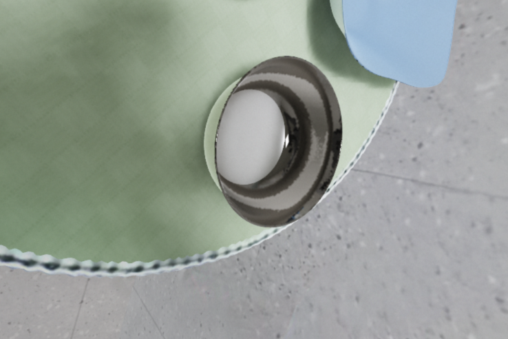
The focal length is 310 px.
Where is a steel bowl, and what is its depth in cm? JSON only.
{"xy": [286, 139], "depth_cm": 29.5}
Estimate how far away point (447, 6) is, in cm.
33.2
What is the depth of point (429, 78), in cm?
32.5
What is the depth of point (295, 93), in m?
0.273
